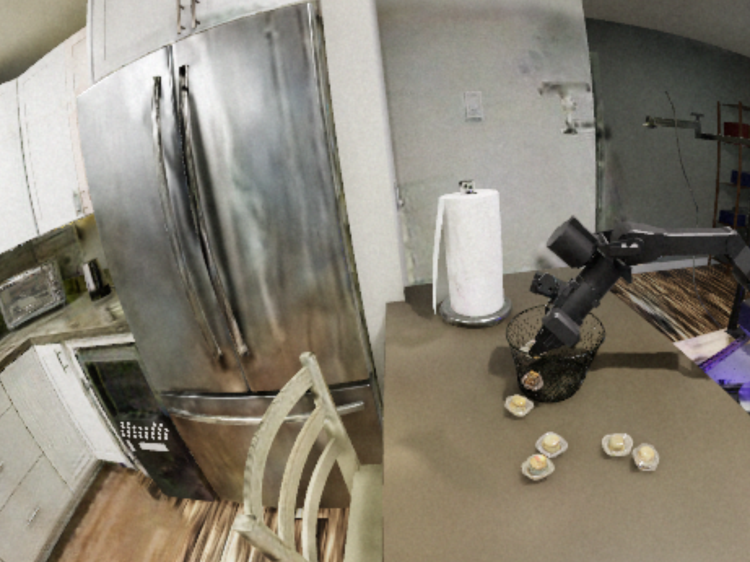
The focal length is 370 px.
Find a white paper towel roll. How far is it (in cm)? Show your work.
Pixel: (479, 284)
Opposite edges: (467, 195), (467, 316)
Span in pixels = 316 − 195 = 121 px
Real span ≈ 28.4 cm
Distance = focal length × real span / span in pixels = 370 × 28.4 / 121 = 86.8 cm
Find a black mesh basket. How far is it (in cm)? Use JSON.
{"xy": [549, 399], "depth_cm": 60.0}
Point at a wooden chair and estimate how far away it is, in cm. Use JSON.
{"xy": [254, 531], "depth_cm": 38.1}
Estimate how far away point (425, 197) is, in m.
1.640
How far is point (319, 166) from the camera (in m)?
0.867
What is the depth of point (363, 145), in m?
0.901
